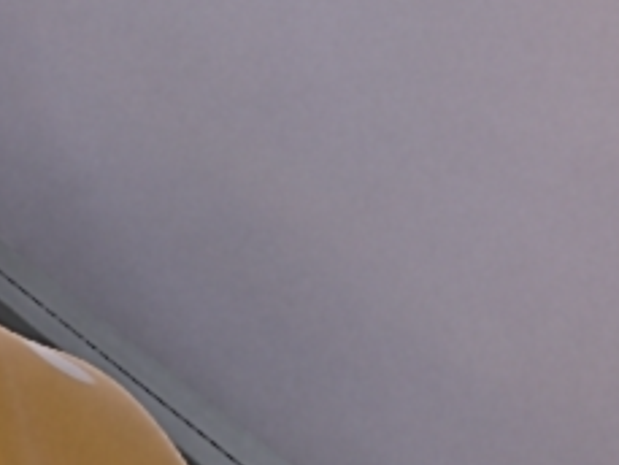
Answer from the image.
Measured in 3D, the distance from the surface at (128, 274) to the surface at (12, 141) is 2.9 in.
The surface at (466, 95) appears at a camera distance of 17.1 in.
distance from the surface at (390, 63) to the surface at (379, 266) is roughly 3.2 in
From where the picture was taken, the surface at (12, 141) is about 29.3 in away.
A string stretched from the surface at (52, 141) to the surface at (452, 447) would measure 8.7 in.
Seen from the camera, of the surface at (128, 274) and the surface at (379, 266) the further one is the surface at (128, 274).
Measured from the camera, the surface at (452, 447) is 21.6 in away.
